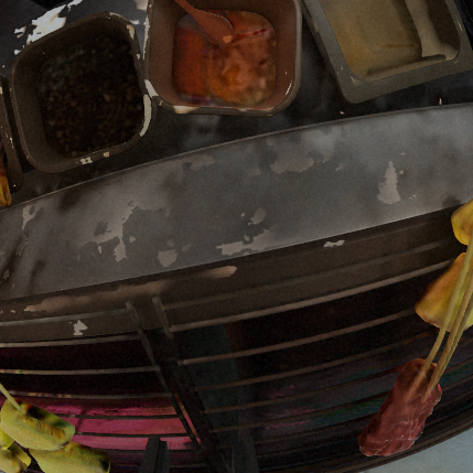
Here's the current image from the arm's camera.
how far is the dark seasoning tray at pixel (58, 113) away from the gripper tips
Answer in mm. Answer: roughly 307 millimeters
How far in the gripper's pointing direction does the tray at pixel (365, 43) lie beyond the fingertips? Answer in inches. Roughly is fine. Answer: roughly 9 inches
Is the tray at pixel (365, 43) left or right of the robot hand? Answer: right
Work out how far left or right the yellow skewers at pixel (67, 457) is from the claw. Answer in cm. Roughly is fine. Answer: left: 10 centimeters
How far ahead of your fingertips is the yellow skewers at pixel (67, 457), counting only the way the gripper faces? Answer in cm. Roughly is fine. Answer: roughly 6 centimeters
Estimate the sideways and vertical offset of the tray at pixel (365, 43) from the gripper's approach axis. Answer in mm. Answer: right: 171 millimeters, up: 243 millimeters
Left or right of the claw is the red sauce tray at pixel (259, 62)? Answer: right
